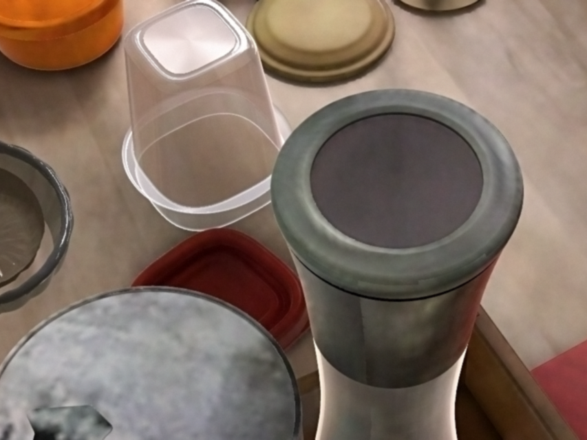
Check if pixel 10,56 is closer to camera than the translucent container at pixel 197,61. no
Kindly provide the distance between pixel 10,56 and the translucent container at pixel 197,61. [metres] 0.152
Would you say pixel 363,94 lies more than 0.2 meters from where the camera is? yes
